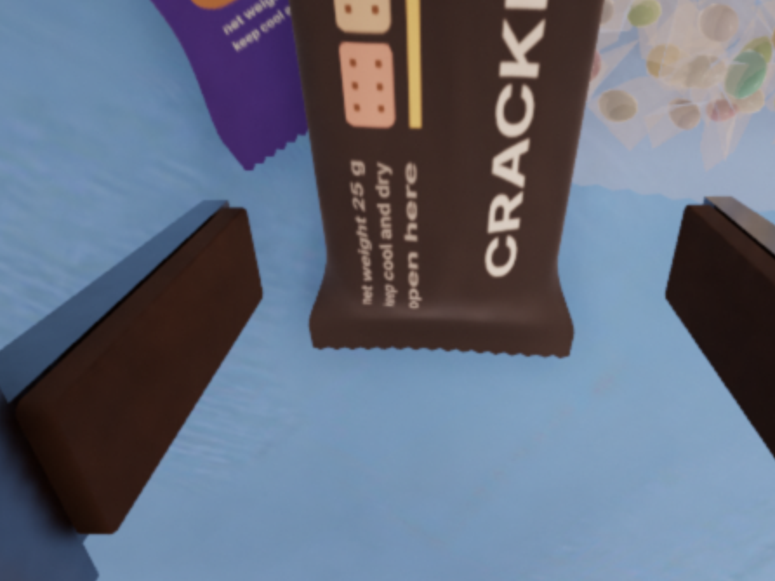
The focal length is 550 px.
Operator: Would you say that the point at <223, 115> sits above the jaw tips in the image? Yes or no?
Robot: Yes.
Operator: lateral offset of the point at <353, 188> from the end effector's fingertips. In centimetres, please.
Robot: 1.7 centimetres to the left to line up with the point at <353, 188>.
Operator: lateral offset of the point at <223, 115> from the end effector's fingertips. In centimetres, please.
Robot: 4.0 centimetres to the left to line up with the point at <223, 115>.
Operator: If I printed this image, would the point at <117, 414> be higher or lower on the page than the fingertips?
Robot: The point at <117, 414> is lower in the image.
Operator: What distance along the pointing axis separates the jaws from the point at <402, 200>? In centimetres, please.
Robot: Around 0.5 centimetres to go.
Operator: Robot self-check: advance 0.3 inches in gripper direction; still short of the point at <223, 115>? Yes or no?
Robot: Yes.
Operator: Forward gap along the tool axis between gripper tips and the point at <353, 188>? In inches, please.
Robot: 0.2 inches along the approach axis.
